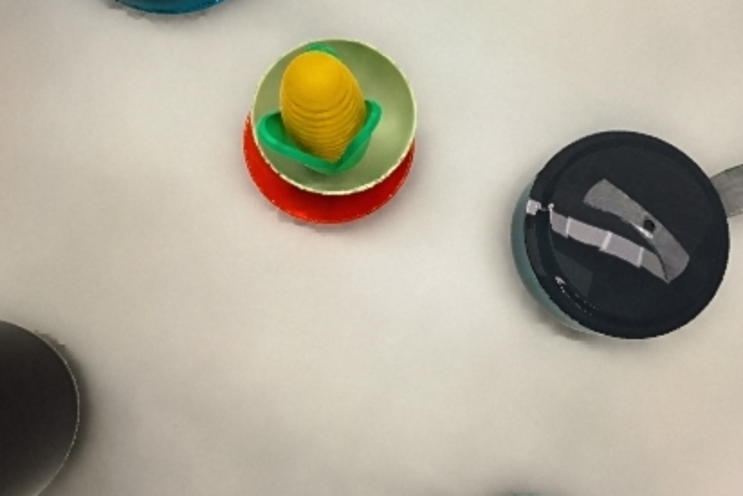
1. The cookware at <650, 242>: how wide in mm? Just the number.
114
2. The cookware at <650, 242> is how far from the toy corn cob at <329, 101> in mm? Just the number.
164
3. Distance of the cookware at <650, 242> from the lens in mm? Just the number.
179
4. How far is the toy corn cob from where the picture was taken in mm? Just the number.
143
